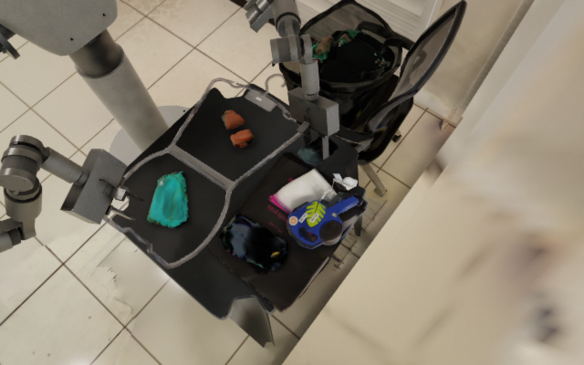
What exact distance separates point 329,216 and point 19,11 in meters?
0.926

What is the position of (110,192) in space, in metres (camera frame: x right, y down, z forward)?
(-0.448, 0.026, 0.959)

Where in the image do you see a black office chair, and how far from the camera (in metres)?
[417,74], 1.221 metres

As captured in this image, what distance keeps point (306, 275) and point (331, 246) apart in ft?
0.372

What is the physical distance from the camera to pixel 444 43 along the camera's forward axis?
1.153 m

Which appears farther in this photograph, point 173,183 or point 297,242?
point 173,183

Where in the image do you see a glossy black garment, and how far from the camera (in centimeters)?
[270,253], 112.7 centimeters

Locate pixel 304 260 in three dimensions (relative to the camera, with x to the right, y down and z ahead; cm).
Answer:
(3.6, 22.9, 114.0)

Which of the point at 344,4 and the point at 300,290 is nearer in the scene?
the point at 300,290

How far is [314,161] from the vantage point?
3.810ft

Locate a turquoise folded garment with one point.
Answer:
[172,200]

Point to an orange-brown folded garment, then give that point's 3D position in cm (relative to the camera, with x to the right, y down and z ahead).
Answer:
[230, 121], at (-20.9, -20.6, 131.7)

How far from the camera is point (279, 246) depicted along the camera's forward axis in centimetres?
113.4

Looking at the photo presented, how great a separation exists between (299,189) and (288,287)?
30.5 centimetres

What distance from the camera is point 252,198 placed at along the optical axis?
122.9 cm

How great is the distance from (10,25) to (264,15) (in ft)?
2.123

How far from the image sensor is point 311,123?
109.0cm

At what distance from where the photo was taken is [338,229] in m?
1.130

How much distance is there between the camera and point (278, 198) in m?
1.217

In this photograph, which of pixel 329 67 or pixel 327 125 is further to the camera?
pixel 329 67

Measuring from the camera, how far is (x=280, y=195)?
1221 mm
